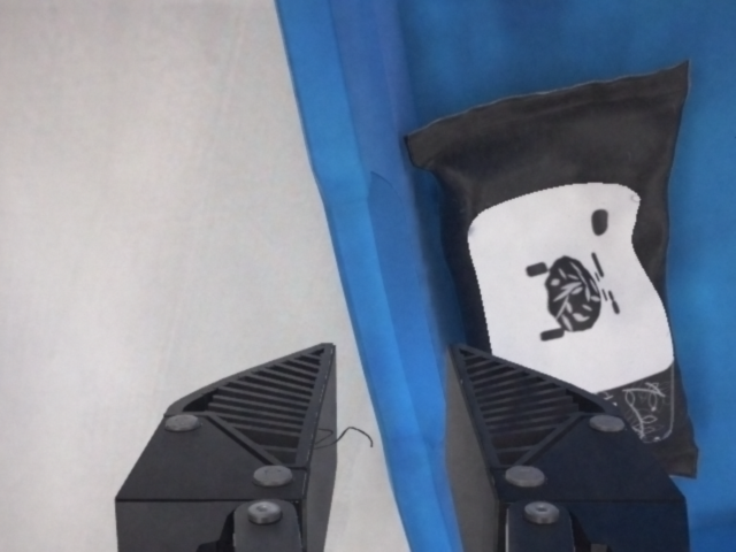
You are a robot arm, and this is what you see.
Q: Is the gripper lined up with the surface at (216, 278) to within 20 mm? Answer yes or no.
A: No
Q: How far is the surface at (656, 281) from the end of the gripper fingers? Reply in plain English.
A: The gap between the jaw tips and the surface at (656, 281) is about 11.7 cm.
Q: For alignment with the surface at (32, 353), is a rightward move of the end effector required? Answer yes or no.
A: No
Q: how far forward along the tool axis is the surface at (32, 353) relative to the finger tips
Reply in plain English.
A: In the pointing direction, the distance still to close between the jaws and the surface at (32, 353) is 12.1 cm.
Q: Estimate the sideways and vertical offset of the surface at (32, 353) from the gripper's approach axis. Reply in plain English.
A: To line the gripper up with the surface at (32, 353) in its own frame, it should move 12.0 cm left and 2.6 cm down.
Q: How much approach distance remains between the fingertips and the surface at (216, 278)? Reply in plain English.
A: The axial distance from the jaws to the surface at (216, 278) is 11.7 cm.
